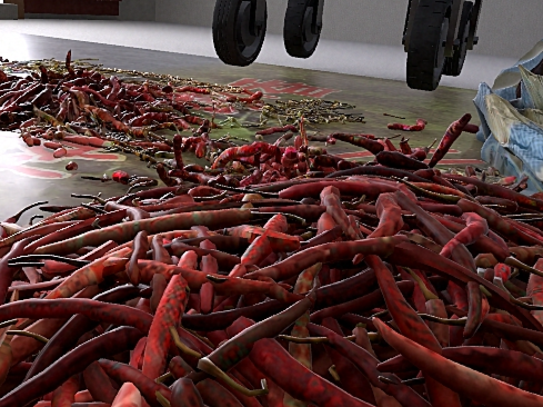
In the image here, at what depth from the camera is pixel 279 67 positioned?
1496 mm

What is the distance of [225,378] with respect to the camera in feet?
0.608

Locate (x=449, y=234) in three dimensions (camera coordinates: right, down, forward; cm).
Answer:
(7.3, 1.3, 25.8)

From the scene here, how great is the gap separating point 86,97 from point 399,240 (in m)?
0.494

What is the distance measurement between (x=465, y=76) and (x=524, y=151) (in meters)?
1.343

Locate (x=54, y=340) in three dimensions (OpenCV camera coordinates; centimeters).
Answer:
(-7.7, 4.9, 20.9)

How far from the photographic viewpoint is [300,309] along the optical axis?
212 mm

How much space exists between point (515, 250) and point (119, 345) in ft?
0.561

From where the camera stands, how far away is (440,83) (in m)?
1.527

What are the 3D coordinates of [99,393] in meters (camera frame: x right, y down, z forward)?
(-0.057, 0.062, 0.194)

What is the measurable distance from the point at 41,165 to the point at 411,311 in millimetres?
369

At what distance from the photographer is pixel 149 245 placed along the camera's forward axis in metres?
0.257

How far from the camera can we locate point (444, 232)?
0.850 feet

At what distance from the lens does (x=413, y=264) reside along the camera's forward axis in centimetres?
23.9

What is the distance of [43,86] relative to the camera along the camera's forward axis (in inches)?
25.43

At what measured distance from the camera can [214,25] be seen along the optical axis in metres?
1.125
